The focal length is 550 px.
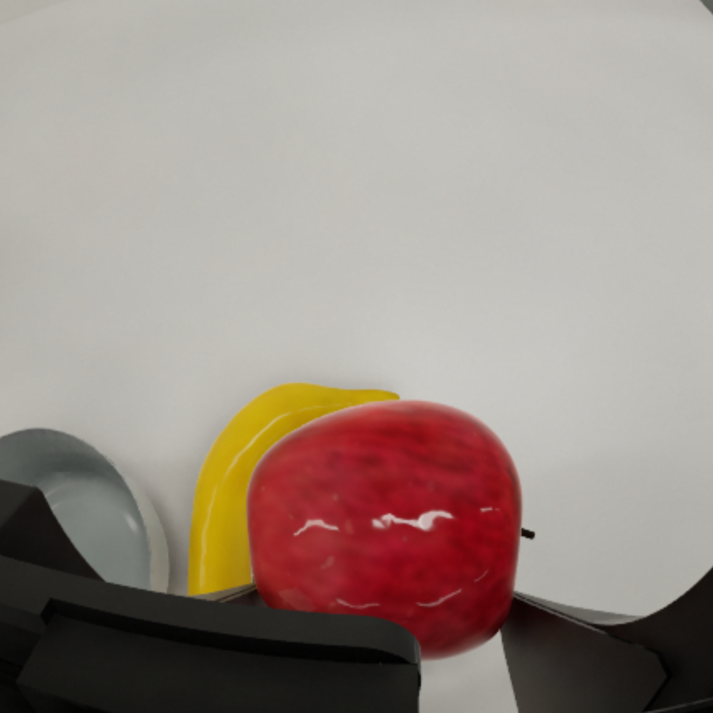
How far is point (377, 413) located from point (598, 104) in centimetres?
34.0

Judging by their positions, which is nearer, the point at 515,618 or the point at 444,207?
the point at 515,618

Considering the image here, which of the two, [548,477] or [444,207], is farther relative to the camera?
[444,207]

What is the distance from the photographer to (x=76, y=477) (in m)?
0.260

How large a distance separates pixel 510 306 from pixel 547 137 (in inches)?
5.40

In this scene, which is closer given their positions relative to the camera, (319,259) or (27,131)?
(319,259)

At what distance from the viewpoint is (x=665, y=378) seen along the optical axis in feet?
0.914

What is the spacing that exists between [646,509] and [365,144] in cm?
27.7

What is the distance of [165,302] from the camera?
0.296m

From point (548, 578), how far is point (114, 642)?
25.4cm

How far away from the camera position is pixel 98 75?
14.38 inches

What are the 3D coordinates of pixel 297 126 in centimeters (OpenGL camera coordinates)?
(-4.0, 15.3, -33.9)

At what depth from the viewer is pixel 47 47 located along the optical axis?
15.13 inches

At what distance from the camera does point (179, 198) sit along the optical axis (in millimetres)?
320

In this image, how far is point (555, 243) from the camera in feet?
1.011

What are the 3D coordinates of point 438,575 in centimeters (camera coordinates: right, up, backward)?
(1.8, -4.9, -11.4)

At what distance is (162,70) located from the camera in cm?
36.4
